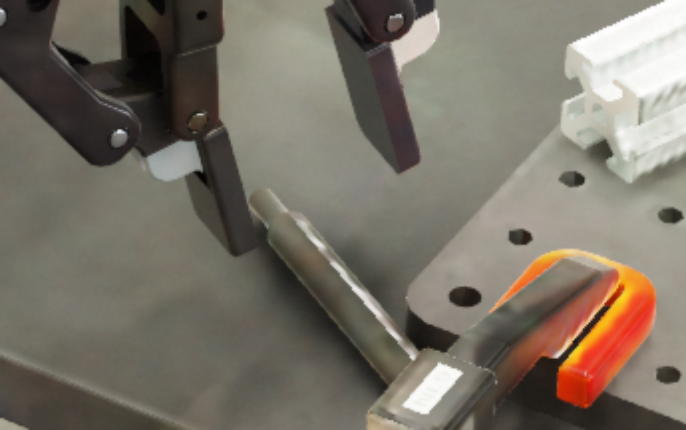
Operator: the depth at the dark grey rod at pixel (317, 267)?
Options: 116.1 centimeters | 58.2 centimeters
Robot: 116.1 centimeters
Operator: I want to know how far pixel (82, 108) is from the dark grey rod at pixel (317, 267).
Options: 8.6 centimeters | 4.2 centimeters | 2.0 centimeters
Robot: 8.6 centimeters
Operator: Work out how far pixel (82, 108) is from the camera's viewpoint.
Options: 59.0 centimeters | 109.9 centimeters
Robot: 109.9 centimeters
